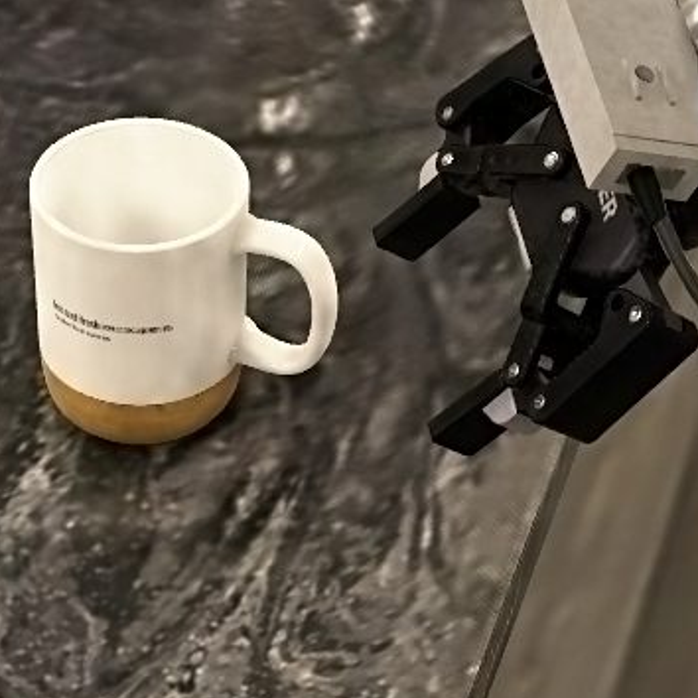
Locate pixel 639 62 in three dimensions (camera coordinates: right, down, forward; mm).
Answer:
(91, -89, 921)

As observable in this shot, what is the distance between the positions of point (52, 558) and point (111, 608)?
3.7 centimetres

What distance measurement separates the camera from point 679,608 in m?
2.527

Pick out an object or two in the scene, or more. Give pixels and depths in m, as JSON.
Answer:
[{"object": "white mug", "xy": [152, 296], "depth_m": 1.168}]

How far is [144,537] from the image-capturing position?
119.3cm

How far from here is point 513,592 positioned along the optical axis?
119.3 cm

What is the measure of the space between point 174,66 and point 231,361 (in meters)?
0.269

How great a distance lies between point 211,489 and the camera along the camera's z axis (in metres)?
1.215

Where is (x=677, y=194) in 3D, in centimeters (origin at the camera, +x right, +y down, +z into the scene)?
(10.2, -4.8, 91.5)

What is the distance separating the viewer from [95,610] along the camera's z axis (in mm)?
1161

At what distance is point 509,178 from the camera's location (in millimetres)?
1051

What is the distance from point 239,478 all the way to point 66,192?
0.139 metres

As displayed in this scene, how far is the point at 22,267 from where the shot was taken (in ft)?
4.335

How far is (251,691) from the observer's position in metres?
1.131

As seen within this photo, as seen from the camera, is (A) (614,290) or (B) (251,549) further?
(B) (251,549)

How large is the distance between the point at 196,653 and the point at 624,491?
1.521 meters
